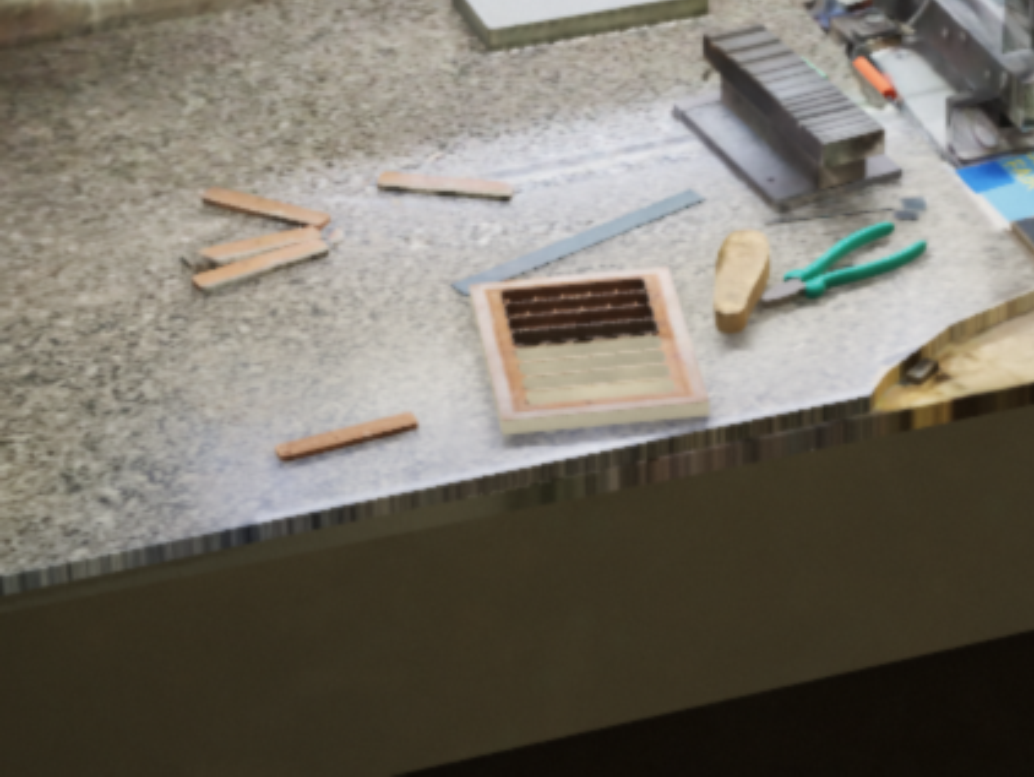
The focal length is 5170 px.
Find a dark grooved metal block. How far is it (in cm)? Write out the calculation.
Location: (839, 143)
Edge pixels: (737, 175), (828, 79)
Apparent size = √((828 − 737)² + (175 − 79)²) = 132 px
True size ≈ 12.4 cm
Distance from the camera = focal length × true size ÷ apparent size = 5170 × 12.4 ÷ 132 = 485.7 cm
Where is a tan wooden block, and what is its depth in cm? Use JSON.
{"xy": [728, 302], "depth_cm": 453.3}
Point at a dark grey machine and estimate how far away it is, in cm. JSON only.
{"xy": [986, 30], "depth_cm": 486.8}
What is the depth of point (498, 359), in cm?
446.7
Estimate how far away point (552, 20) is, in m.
4.993
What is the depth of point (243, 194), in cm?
473.5
